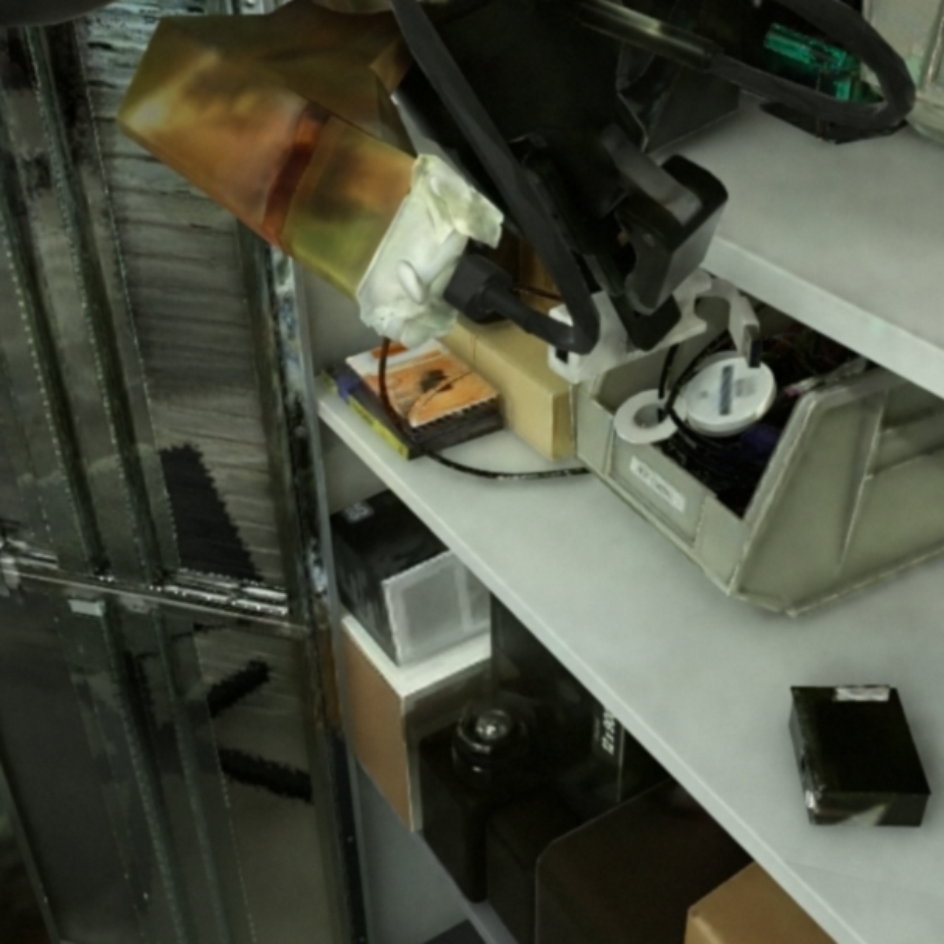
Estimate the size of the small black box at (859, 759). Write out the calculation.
True size ≈ 8.4 cm
Edges: (858, 684), (861, 825)
Size in the image = √((861 − 858)² + (825 − 684)²) = 141 px
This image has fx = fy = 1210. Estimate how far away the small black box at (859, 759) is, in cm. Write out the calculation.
Distance = focal length × true size ÷ size in the image = 1210 × 8.4 ÷ 141 = 72.1 cm
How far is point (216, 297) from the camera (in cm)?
97.5
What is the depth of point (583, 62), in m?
0.340
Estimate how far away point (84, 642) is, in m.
1.229
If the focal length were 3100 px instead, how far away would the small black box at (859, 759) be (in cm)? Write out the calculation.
Distance = focal length × true size ÷ size in the image = 3100 × 8.4 ÷ 141 = 184.7 cm
